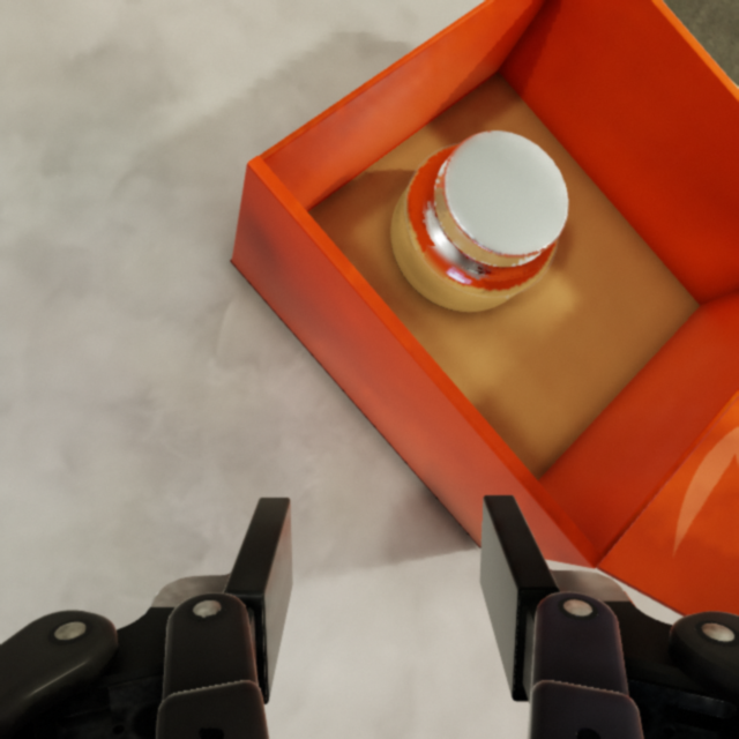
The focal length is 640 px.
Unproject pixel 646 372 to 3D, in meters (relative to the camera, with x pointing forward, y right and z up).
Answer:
(0.360, 0.154, -0.002)

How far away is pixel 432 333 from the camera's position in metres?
0.342

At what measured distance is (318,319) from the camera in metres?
0.282

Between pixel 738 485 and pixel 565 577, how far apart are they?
15.3cm

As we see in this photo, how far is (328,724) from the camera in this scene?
294 mm

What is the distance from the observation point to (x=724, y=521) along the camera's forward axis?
22.3 centimetres

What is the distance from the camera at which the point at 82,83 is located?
32.4cm

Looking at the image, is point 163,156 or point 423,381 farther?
point 163,156

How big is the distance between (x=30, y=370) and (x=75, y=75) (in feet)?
0.498

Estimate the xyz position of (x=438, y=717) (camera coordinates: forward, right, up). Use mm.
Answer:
(307, 33, -166)

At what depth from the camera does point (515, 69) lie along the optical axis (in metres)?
0.376

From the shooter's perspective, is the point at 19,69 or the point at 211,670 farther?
the point at 19,69

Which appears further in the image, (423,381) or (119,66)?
(119,66)

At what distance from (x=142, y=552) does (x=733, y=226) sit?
33.7 centimetres

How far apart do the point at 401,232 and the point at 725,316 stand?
0.179 metres

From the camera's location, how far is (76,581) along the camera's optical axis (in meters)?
0.280

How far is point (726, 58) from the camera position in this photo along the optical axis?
4.915ft

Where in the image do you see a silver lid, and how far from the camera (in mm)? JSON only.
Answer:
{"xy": [520, 207], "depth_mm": 296}
